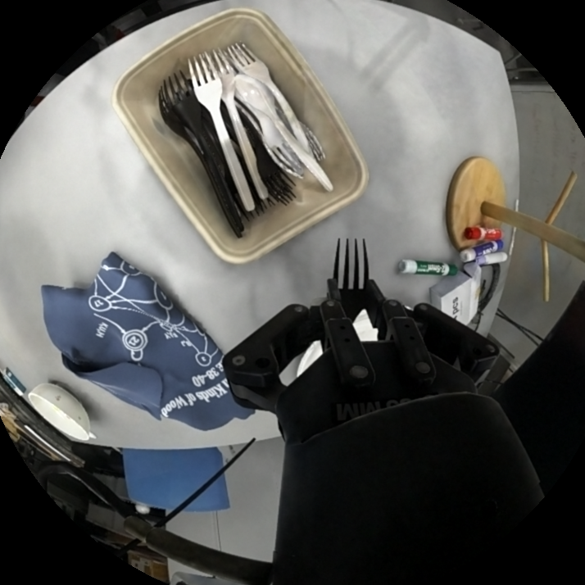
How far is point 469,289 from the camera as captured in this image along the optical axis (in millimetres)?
293

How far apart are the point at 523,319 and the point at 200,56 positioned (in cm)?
138.5

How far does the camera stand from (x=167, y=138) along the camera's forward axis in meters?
0.146

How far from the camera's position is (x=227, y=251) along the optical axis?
0.183 meters

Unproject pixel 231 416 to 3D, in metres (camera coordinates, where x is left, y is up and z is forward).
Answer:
(0.101, -0.204, 0.320)

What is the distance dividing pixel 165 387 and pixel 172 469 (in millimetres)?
717

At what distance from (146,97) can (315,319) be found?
0.812 feet

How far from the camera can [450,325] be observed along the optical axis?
97mm

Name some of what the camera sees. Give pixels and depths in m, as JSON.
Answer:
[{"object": "black plastic fork", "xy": [354, 304], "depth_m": 0.170}, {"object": "white plastic fork", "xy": [273, 141], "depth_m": 0.173}, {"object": "white bowl", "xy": [81, 415], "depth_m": 0.275}, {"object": "green marker", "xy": [409, 267], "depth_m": 0.263}, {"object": "blue cloth", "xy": [172, 352], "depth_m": 0.271}, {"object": "wooden mug tree", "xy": [481, 203], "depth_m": 0.236}]

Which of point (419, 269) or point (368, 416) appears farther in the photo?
point (419, 269)

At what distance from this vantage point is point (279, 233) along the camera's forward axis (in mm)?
186

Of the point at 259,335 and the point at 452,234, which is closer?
the point at 259,335

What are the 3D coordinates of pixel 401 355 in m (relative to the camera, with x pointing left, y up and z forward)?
(-0.044, -0.026, 0.080)

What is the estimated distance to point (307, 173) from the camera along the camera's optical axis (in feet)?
0.667

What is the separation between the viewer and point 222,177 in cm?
17.9

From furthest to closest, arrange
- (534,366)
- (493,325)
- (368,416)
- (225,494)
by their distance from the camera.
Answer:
(493,325) → (225,494) → (534,366) → (368,416)

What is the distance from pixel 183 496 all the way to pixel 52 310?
854 millimetres

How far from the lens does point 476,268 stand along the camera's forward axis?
0.938ft
